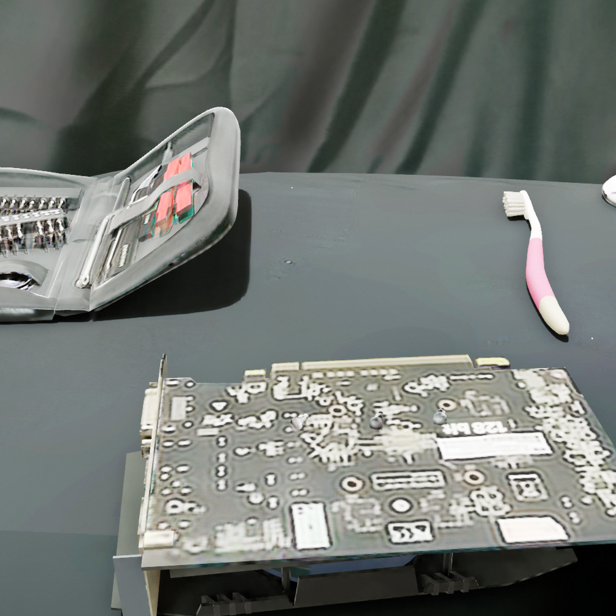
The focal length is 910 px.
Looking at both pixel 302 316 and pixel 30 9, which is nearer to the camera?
pixel 302 316

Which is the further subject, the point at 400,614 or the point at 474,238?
the point at 474,238

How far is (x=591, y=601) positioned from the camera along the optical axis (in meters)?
0.324

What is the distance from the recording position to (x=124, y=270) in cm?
48.4

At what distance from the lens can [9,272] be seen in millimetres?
506

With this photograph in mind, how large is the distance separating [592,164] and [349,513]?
43.6 cm

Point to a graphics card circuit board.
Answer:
(211, 497)

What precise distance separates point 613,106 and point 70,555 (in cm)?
47.7

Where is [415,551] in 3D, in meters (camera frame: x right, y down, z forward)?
(0.034, 0.078, 0.288)

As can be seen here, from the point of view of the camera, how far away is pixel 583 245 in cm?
55.7

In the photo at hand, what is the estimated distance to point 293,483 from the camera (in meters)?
0.317

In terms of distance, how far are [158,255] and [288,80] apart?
0.715ft

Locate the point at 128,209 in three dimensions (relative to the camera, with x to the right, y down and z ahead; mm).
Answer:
(-109, -60, 552)

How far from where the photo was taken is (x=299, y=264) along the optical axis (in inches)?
21.34

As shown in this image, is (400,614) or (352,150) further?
(352,150)

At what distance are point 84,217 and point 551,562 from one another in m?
0.368

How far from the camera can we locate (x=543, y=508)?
30.4 cm

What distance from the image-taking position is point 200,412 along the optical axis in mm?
353
